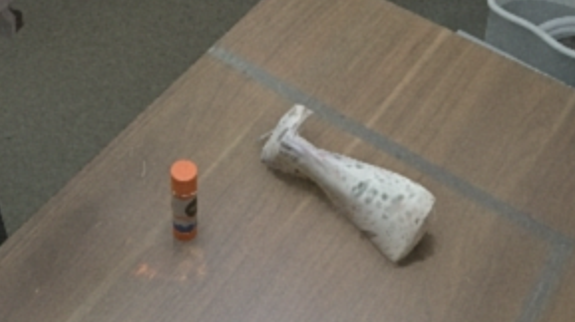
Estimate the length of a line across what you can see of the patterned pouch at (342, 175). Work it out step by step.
Actual span ≈ 18.6 cm
Edge pixels: (278, 125), (421, 236)
Apparent span = √((421 − 278)² + (236 − 125)²) = 181 px
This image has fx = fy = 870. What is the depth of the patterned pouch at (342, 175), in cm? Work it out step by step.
Depth = focal length × actual span ÷ apparent span = 870 × 18.6 ÷ 181 = 89.4 cm
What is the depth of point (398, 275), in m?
0.870
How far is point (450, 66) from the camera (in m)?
1.072
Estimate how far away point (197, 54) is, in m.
2.288
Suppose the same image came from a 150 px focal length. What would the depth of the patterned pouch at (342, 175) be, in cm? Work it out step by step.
Depth = focal length × actual span ÷ apparent span = 150 × 18.6 ÷ 181 = 15.4 cm
